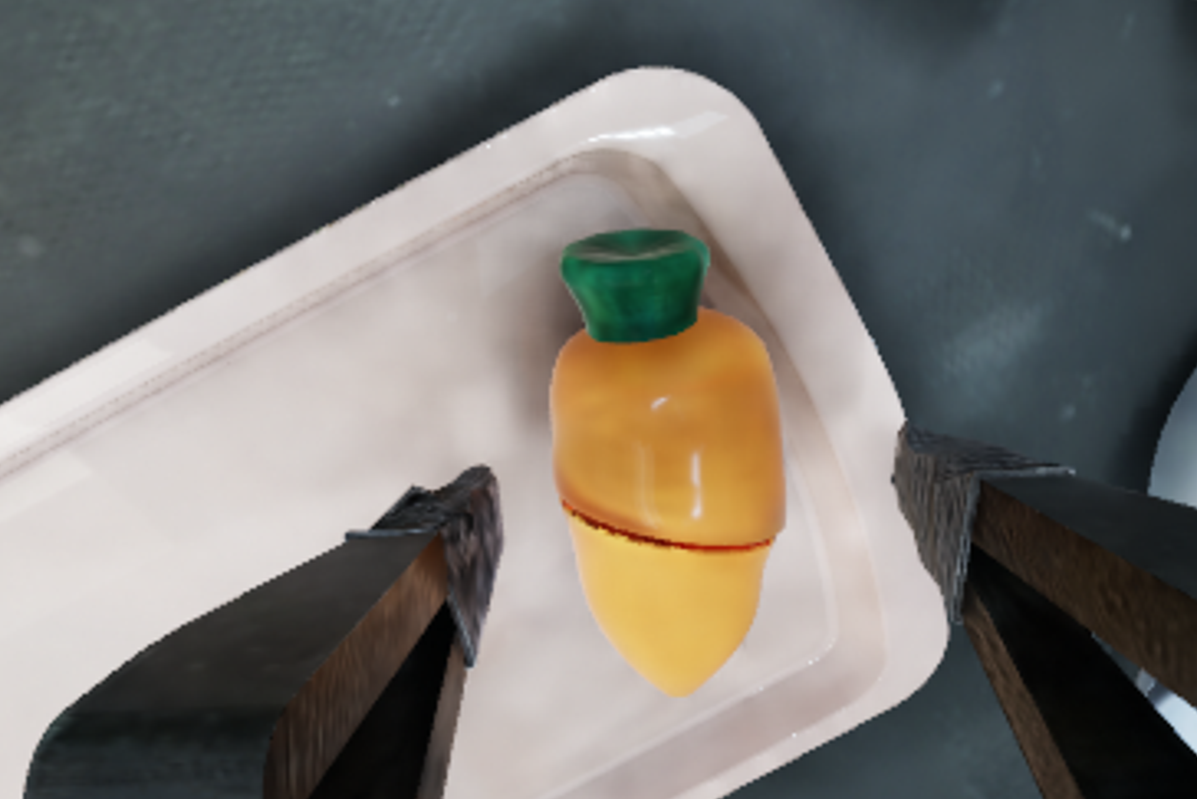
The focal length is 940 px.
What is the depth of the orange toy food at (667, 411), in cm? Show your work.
Physical size: about 4.3 cm
Edge pixels: (667, 230), (667, 539)
Size in the image = 539 - 230 = 309 px
Distance from the camera = focal length * physical size / size in the image = 940 * 4.3 / 309 = 13.1 cm
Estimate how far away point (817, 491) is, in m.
0.177
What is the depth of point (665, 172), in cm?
13.0
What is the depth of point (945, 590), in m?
0.132
